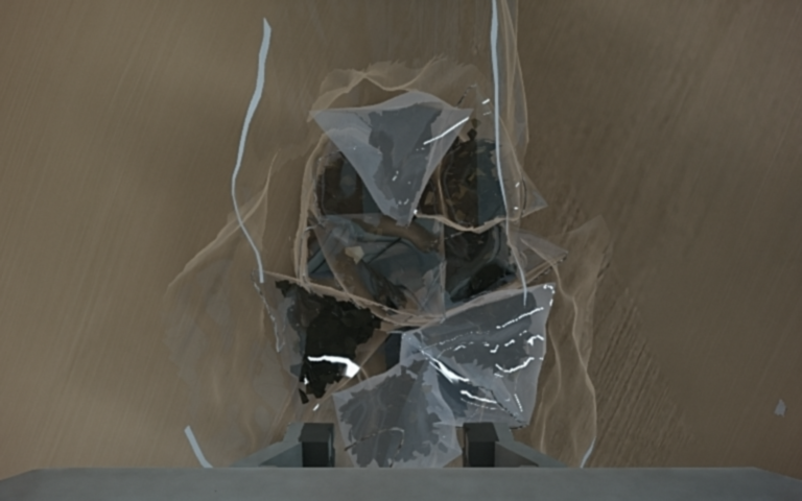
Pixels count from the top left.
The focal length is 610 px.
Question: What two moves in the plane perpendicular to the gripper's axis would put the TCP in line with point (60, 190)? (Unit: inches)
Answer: left by 5.4 in, up by 3.2 in

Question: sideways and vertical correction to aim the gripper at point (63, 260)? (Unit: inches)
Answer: left by 5.4 in, up by 2.1 in

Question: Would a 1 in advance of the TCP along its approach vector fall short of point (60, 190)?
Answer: yes

